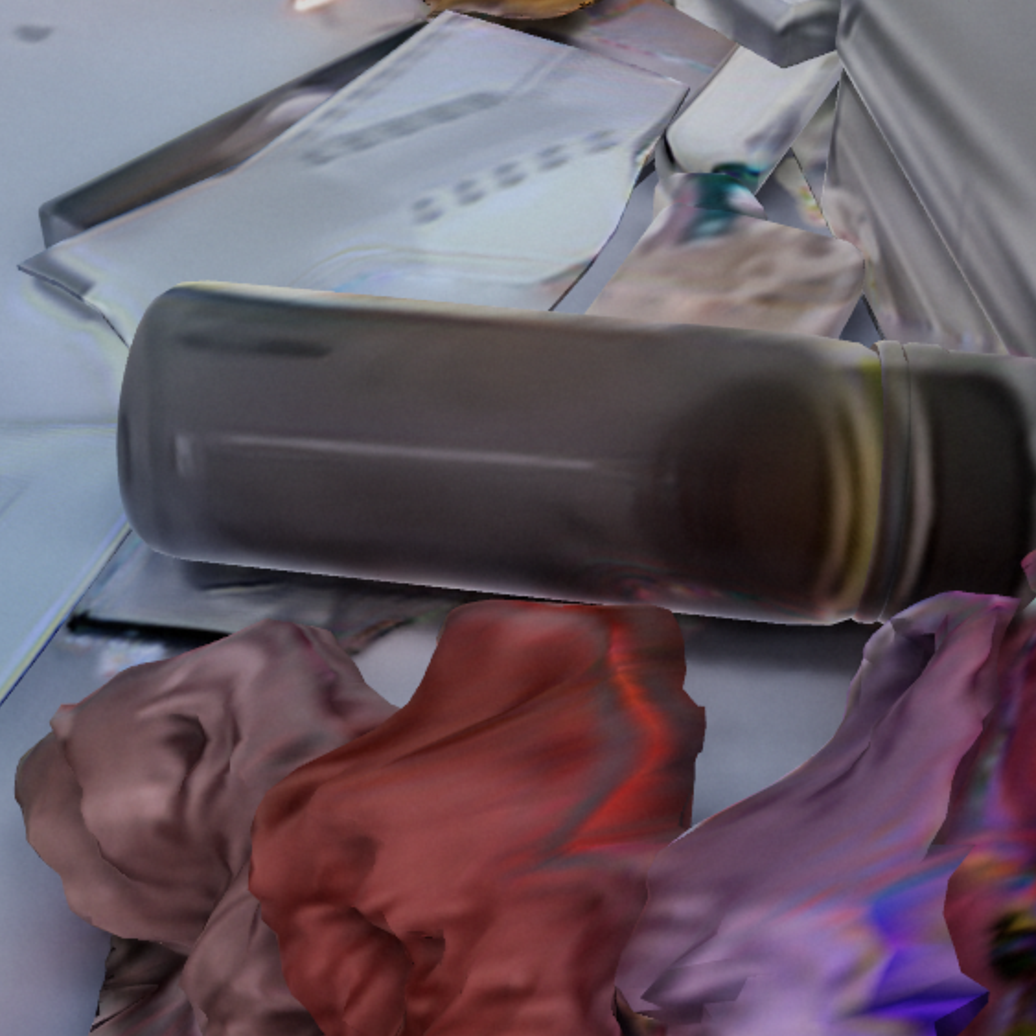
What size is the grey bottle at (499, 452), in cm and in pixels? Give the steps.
Real span ≈ 17.5 cm
Endpoints: (117, 418), (879, 486)
Apparent span = √((879 − 117)² + (486 − 418)²) = 765 px
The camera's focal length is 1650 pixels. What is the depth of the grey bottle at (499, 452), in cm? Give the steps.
Distance from the camera = focal length × real span ÷ apparent span = 1650 × 17.5 ÷ 765 = 37.7 cm
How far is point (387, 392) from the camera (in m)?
0.378
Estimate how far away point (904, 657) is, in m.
0.316
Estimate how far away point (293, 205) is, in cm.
51.1
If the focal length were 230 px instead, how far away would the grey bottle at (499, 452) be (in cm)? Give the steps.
Distance from the camera = focal length × real span ÷ apparent span = 230 × 17.5 ÷ 765 = 5.3 cm
